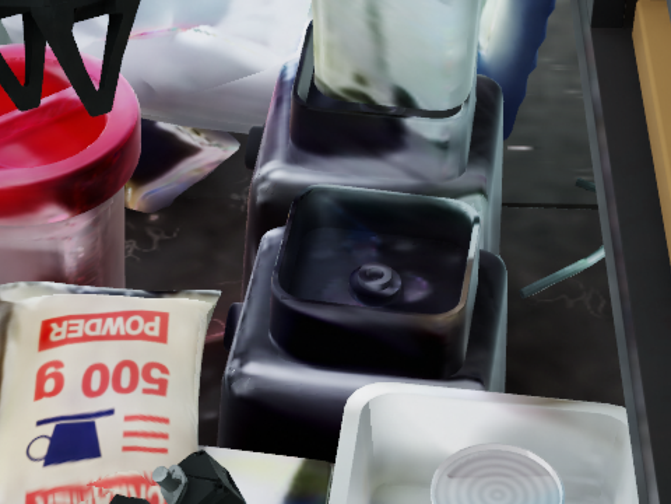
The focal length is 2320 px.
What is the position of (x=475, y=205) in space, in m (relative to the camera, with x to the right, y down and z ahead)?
(0.100, -0.033, 1.647)

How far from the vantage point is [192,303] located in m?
1.442

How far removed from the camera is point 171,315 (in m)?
1.418

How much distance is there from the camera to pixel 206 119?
1.906 meters

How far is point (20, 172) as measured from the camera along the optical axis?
62.83 inches

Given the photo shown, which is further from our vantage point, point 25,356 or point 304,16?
point 304,16

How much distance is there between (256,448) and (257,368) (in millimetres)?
60

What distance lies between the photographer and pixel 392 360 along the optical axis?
1496 millimetres

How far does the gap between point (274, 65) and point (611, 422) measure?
57.4 centimetres

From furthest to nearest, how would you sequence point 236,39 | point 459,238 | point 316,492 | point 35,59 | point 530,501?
1. point 236,39
2. point 459,238
3. point 35,59
4. point 316,492
5. point 530,501

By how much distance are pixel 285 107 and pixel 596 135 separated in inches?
16.02

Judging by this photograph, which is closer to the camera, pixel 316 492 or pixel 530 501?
pixel 530 501

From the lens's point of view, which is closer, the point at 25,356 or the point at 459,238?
the point at 25,356

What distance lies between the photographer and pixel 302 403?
4.931ft

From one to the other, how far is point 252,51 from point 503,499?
63.2 centimetres

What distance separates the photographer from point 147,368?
54.11 inches

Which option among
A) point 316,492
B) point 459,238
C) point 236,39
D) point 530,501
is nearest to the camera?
point 530,501

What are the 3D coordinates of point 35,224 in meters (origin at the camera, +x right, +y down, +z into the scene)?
(-0.208, -0.019, 1.611)

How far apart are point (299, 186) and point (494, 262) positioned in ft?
0.517

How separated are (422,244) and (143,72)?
34.0 cm

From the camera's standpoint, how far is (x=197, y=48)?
1.811m

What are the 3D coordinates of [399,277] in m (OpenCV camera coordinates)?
(0.042, 0.017, 1.539)

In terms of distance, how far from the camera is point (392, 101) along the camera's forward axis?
1.623 m
